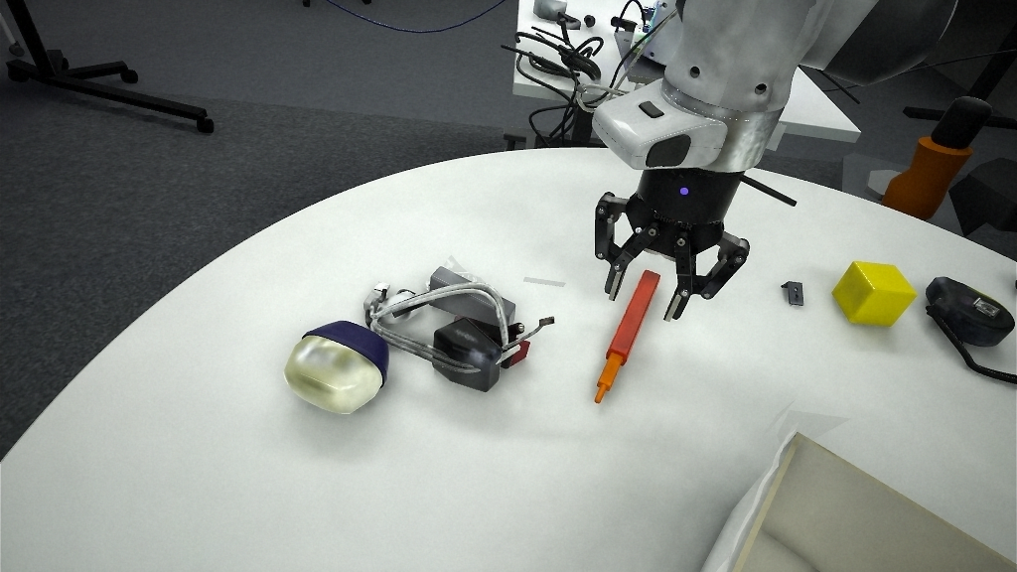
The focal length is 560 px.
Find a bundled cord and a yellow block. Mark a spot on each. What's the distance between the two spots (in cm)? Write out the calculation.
Bundled cord: at (456, 357), depth ≈ 45.3 cm
Yellow block: at (890, 292), depth ≈ 57.8 cm
Difference in the image plane ≈ 44.3 cm
Depth difference = 57.8 - 45.3 = 12.5 cm
Distance = √(difference in the image plane² + depth difference²) = √(44.3² + 12.5²) = 46.0 cm
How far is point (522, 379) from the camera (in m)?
0.494
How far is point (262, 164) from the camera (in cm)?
199.9
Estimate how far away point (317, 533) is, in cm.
37.4
